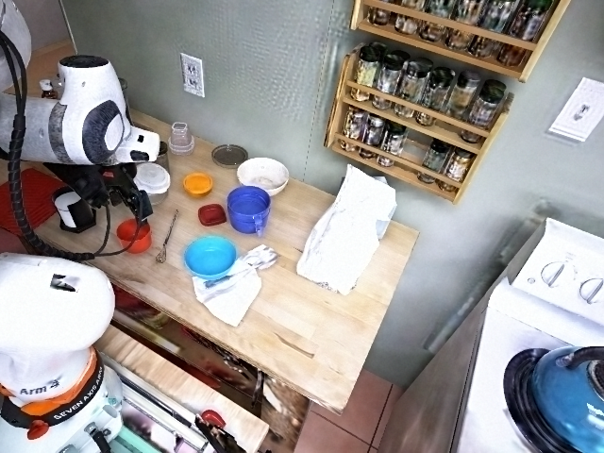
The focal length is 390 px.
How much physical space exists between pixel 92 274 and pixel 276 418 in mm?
798

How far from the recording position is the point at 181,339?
1.199m

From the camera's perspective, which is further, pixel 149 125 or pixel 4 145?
pixel 149 125

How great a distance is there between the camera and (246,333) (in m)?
0.805

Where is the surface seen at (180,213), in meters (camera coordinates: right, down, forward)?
(-0.315, -0.033, 1.011)

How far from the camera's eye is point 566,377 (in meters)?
0.699

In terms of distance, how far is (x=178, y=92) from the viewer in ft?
3.830

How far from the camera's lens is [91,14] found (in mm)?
1127

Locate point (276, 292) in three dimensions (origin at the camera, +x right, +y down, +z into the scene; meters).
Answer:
(-0.059, 0.148, 0.881)

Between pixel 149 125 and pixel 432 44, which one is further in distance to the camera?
pixel 149 125

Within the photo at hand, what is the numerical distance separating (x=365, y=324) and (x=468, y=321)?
0.357 metres

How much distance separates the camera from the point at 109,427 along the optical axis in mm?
659

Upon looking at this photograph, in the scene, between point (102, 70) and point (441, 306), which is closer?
point (102, 70)

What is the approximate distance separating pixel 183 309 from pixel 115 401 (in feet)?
0.724

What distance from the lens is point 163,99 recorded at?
1.214m

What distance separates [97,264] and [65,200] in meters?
0.173

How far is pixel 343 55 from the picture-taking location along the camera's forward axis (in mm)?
869
